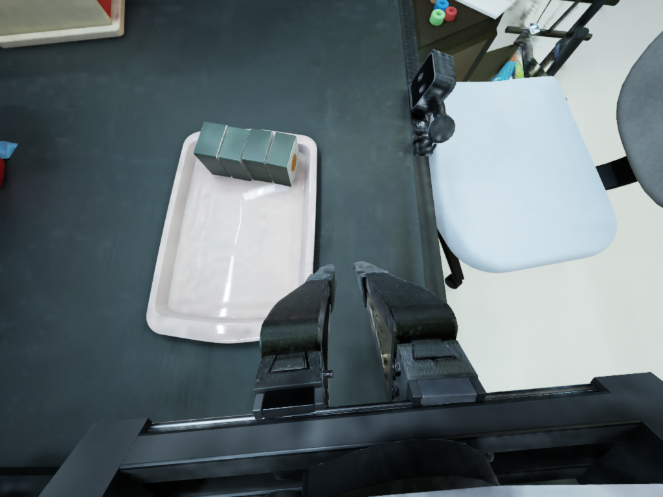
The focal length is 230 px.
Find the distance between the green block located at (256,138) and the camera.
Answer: Approx. 0.224 metres
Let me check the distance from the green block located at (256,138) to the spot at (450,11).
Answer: Approx. 0.577 metres
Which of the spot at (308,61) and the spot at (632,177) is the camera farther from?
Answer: The spot at (632,177)
